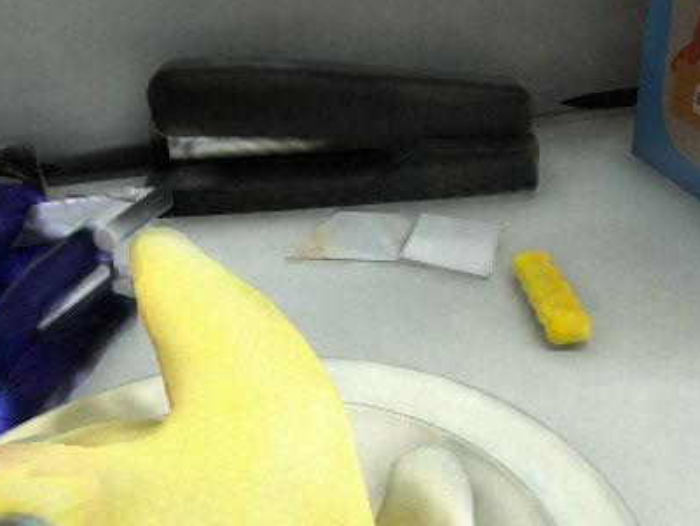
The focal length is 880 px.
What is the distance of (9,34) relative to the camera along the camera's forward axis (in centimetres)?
37.8

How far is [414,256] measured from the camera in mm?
313

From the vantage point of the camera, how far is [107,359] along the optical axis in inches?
10.64

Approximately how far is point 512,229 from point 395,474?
0.545 feet

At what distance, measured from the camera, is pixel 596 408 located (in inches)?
9.12

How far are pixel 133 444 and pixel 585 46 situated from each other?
0.37 meters

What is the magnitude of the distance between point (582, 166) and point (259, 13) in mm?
159

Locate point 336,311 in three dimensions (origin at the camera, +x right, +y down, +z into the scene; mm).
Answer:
(-4, 16, 288)

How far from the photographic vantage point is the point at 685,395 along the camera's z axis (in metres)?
0.23

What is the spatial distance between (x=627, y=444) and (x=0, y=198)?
0.622 feet

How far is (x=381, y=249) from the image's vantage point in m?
0.33

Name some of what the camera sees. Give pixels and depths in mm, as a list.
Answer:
- small white paper scrap [390, 238]: 333 mm
- yellow toy fry [559, 318]: 257 mm

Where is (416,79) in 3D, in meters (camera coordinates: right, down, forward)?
(0.028, -0.074, 0.358)

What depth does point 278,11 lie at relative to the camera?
399 mm

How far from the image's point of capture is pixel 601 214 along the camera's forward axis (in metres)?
0.35
